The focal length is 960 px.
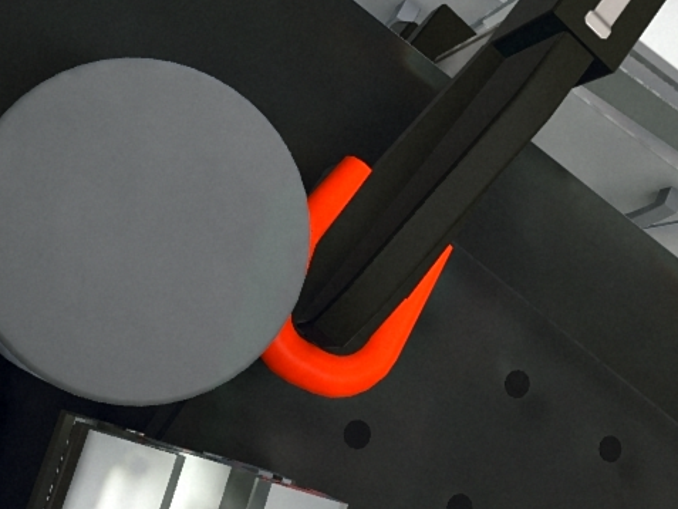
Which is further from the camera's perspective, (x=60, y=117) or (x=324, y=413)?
(x=324, y=413)

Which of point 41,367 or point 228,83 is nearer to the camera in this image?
point 41,367

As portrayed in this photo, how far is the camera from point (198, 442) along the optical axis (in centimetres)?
17.3

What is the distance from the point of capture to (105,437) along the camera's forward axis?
0.421 ft

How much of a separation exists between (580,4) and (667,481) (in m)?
0.10

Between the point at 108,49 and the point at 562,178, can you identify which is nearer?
the point at 108,49

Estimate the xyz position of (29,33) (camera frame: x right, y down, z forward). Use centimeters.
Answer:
(-5.9, -4.2, 18.0)

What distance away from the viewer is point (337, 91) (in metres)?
0.20

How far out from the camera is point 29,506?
0.16 meters

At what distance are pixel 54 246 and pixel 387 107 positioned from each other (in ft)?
0.34

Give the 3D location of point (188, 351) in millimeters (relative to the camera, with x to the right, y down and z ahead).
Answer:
(-19, 12, 122)

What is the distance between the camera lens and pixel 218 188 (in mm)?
125

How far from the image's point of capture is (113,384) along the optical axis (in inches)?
4.65

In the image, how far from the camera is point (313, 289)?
17.4 cm

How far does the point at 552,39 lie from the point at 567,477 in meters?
0.09

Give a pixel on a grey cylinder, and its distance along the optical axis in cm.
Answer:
(148, 231), 12.1 cm

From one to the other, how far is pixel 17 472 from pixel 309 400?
54 millimetres

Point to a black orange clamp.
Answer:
(577, 31)

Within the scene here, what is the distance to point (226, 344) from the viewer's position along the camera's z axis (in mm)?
124
